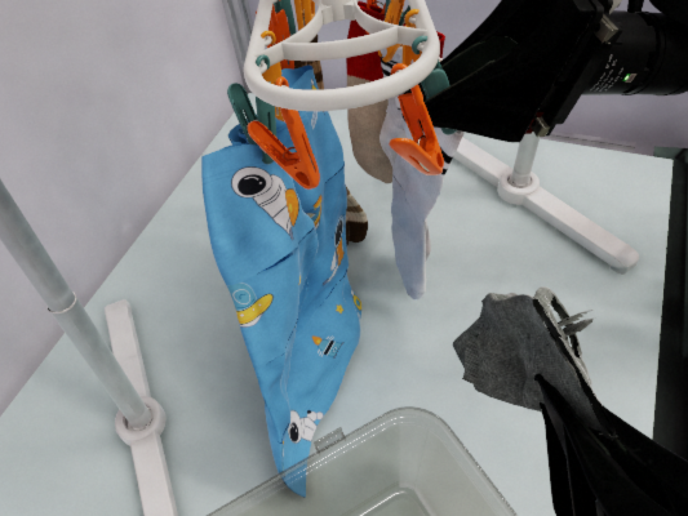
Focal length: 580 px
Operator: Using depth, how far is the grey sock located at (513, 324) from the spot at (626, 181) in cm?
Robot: My estimate is 58.2 cm.
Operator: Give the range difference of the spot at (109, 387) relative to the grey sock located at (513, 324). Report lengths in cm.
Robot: About 19.9 cm.
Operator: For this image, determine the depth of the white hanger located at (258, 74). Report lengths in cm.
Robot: Maybe 37.0 cm.
